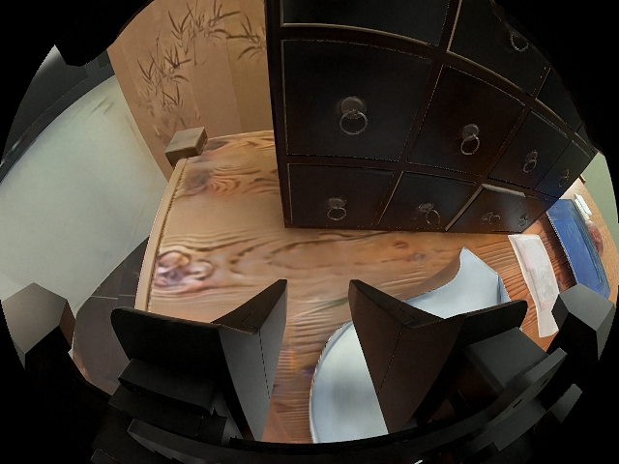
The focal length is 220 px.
What is the depth value of point (345, 381)? A rough figure will do.
Around 16 cm.
Between point (398, 15) and the whitish rectangular sheet at (540, 267), which is nearer the lens?
Point (398, 15).
Where along the depth axis is point (242, 311), counting from the camera? A rough figure will do.
Around 6 cm.
how far apart the whitish rectangular sheet at (540, 267) and point (345, 381)
A rough figure will do.
Around 36 cm.
